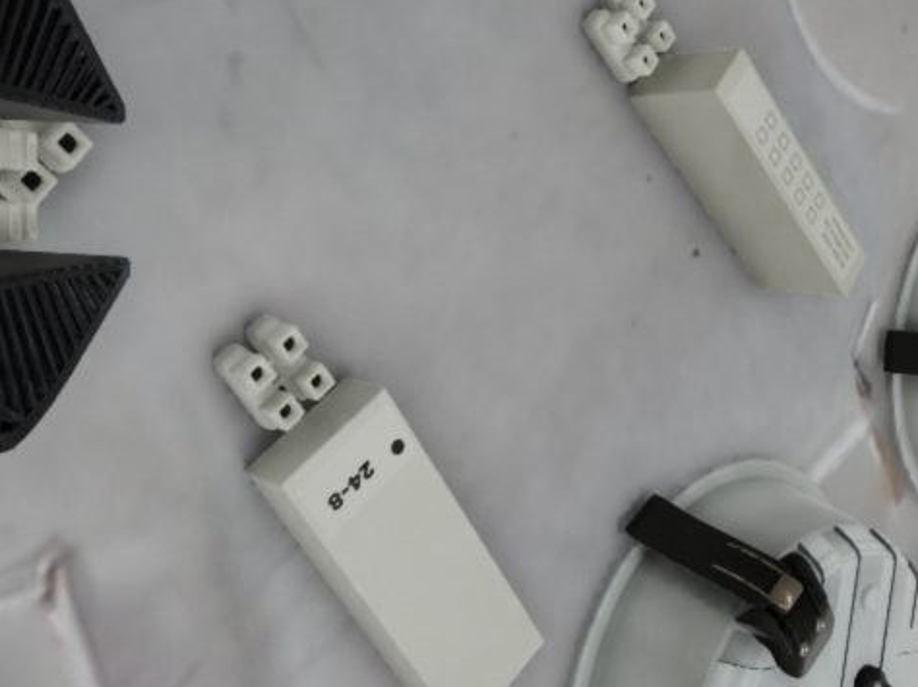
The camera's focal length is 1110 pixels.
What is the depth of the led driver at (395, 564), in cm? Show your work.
Real span ≈ 3.8 cm
Edges: (343, 603), (464, 514)
Span in the image = √((464 − 343)² + (603 − 514)²) = 150 px
Depth = focal length × real span / span in the image = 1110 × 3.8 / 150 = 28.1 cm
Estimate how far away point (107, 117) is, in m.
0.18
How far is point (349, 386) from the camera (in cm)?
27.7
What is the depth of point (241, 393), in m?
0.26
